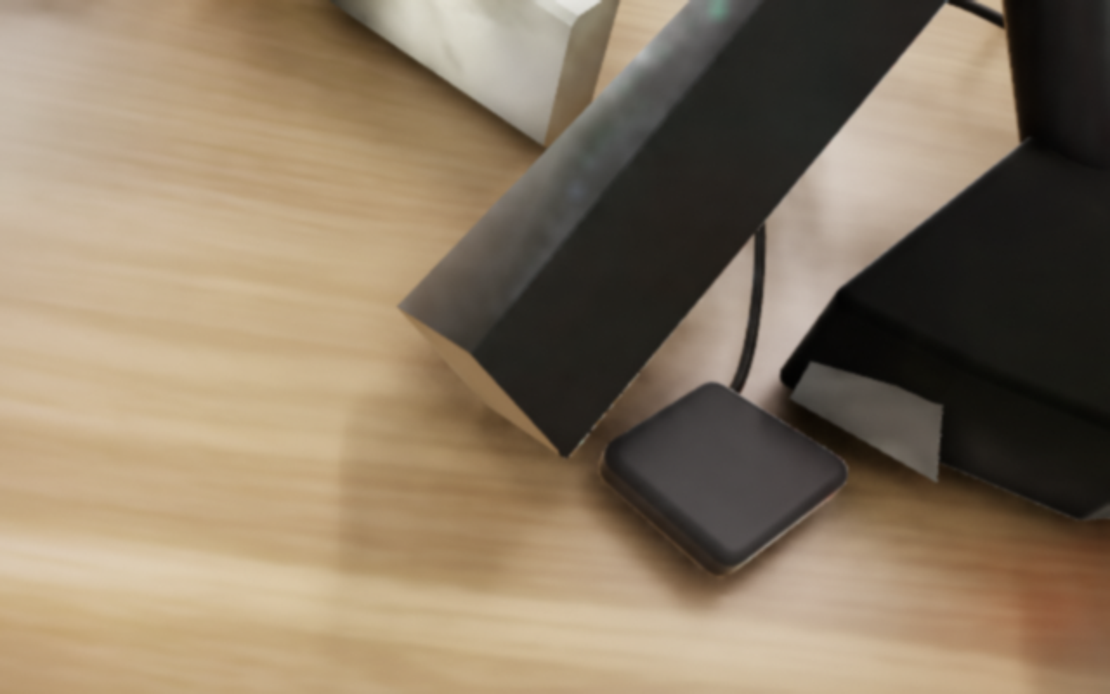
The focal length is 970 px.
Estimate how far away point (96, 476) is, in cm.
18.0
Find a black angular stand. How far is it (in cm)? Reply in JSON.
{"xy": [613, 226], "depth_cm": 15.5}
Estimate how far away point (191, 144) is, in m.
0.222
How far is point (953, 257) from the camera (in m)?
0.192
